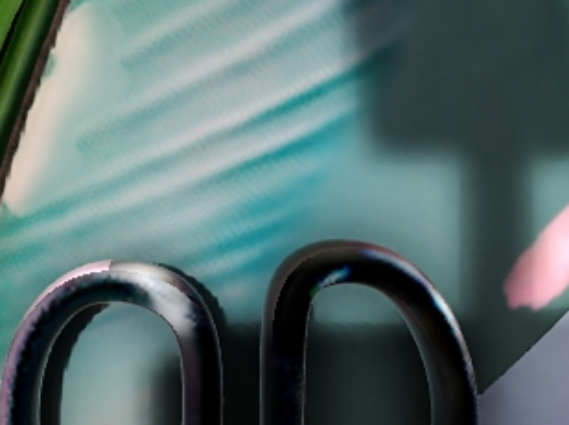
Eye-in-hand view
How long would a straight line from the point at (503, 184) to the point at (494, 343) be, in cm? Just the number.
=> 3.1
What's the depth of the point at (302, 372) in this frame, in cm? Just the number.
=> 9.6
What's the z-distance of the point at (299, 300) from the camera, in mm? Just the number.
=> 94
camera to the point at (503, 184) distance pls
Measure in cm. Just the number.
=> 11.3
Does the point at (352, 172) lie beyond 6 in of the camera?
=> Nope.
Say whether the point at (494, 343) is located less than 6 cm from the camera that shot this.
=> Nope.
